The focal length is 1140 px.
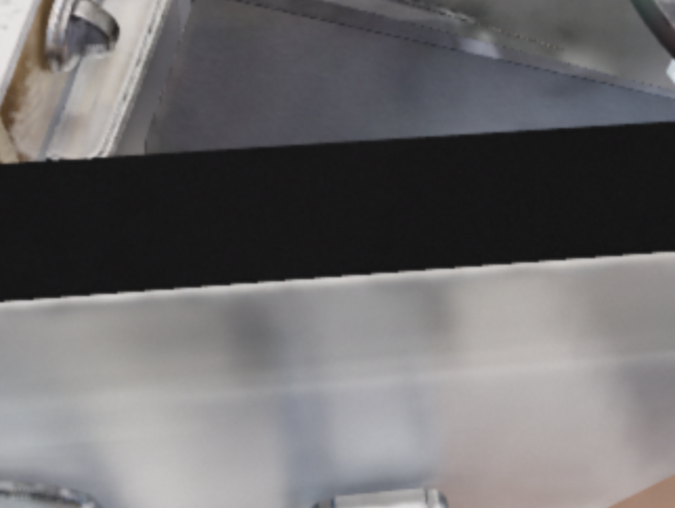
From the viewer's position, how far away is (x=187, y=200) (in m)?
0.07

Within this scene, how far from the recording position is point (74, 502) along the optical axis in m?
0.11

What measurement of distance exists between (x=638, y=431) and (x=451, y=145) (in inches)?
2.47

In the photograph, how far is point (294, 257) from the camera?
0.220 ft

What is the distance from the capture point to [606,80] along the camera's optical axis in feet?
1.34

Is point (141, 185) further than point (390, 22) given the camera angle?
No

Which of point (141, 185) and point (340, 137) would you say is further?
point (340, 137)

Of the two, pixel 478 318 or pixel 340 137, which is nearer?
pixel 478 318

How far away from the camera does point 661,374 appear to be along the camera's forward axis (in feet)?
0.32

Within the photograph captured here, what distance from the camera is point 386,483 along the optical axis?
13.7cm

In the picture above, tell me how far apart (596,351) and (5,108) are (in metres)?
0.52

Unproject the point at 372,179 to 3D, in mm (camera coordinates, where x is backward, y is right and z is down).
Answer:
(-69, 2, -4)

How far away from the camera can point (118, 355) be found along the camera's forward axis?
0.08 meters

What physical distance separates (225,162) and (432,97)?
33.7 centimetres

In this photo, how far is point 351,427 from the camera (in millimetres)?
104

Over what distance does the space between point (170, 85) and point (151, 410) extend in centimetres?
31.1

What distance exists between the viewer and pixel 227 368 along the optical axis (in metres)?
0.08

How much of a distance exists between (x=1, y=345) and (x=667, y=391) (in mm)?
62

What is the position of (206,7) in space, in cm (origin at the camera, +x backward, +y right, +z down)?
(-40.3, -4.6, -8.5)

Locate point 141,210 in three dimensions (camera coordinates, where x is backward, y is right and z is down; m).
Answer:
(-0.067, -0.012, -0.003)
